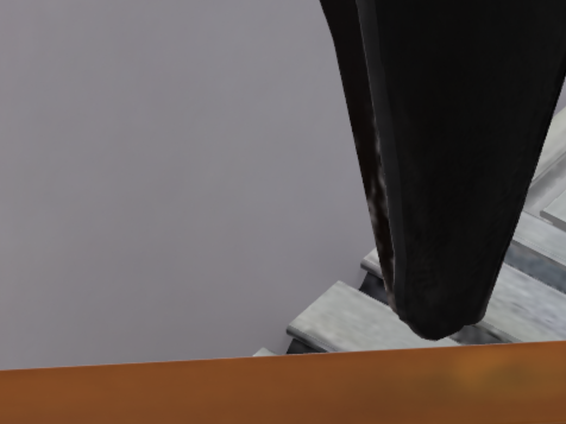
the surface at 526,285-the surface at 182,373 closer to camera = The surface at 182,373.
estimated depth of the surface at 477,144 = 59.1 cm.
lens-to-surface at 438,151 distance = 58.5 cm.
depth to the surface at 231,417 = 65.7 cm.
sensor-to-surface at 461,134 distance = 58.8 cm.
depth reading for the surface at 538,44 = 59.7 cm.
